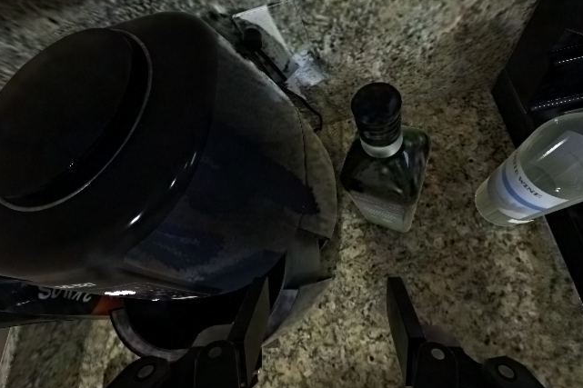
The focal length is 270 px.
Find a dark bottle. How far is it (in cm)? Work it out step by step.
Position in the image: (381, 171)
Edge pixels: (344, 162), (422, 184)
Apparent size = sqrt((422 - 344)**2 + (184 - 162)**2) = 81 px
True size ~ 7.0 cm
Depth = focal length * true size / apparent size = 270 * 7.0 / 81 = 23.3 cm
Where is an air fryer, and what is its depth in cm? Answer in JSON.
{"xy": [105, 125], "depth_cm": 16.4}
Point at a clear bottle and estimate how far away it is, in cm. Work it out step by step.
Position in the image: (540, 184)
Edge pixels: (541, 125), (571, 205)
Apparent size = sqrt((571 - 541)**2 + (205 - 125)**2) = 85 px
True size ~ 8.0 cm
Depth = focal length * true size / apparent size = 270 * 8.0 / 85 = 25.4 cm
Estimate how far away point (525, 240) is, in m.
0.38
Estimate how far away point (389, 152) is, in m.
0.20
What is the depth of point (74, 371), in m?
0.46
